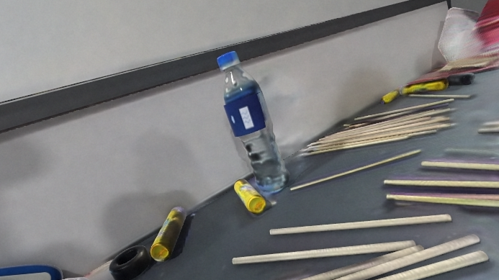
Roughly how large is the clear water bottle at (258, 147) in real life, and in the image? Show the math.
True size ≈ 20.7 cm
Opposite edges: (232, 66), (273, 191)
Apparent size = √((273 − 232)² + (191 − 66)²) = 132 px
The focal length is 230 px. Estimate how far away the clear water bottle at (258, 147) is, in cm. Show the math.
Distance = focal length × true size / apparent size = 230 × 20.7 / 132 = 36.1 cm
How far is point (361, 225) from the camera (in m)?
0.24
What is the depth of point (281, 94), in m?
0.54
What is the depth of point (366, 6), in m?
0.70
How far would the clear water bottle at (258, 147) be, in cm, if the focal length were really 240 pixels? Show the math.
Distance = focal length × true size / apparent size = 240 × 20.7 / 132 = 37.6 cm
